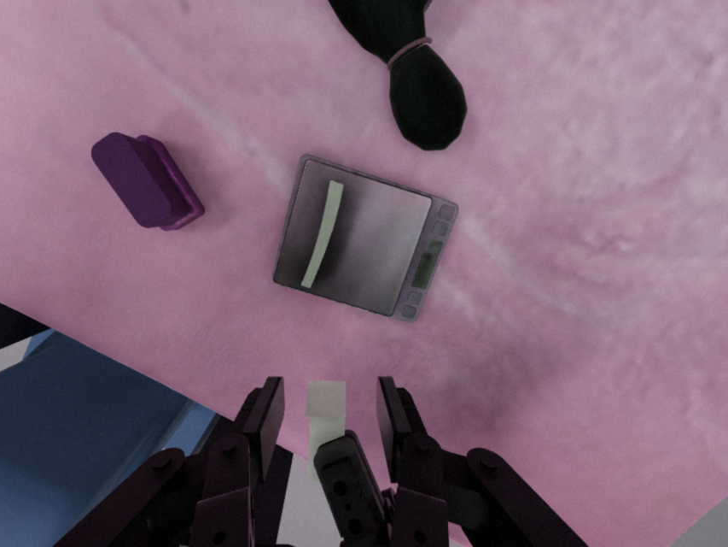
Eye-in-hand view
1. If I'm looking through this camera, how far away is the bent white strip @ (333, 392)? A rough figure will do.
about 0.13m
2. If I'm looking through this camera, how far away is the curved light green block @ (329, 210)? A rough figure will do.
about 0.18m
3. If I'm looking through this camera, how far away is the purple block @ (157, 183)? A rough figure will do.
about 0.16m
4. If I'm looking through this camera, how far away is the point at (456, 120)? A rough figure will do.
about 0.17m
